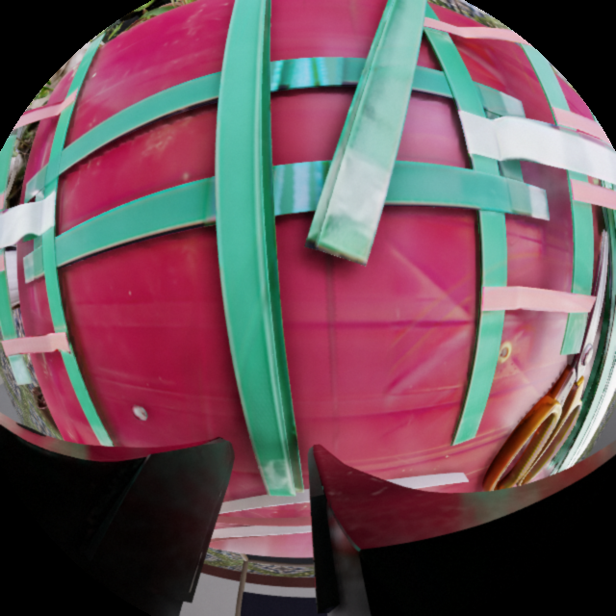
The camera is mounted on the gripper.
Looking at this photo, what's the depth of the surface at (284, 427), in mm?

Roughly 84 millimeters.

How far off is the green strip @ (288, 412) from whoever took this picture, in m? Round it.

0.08 meters or so.

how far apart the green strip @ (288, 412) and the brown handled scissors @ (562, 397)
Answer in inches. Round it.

I get 7 inches.

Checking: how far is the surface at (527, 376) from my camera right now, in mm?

About 93 millimeters.

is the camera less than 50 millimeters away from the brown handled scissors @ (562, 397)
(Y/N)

N.

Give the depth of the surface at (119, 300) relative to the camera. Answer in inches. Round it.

It's 3 inches away.

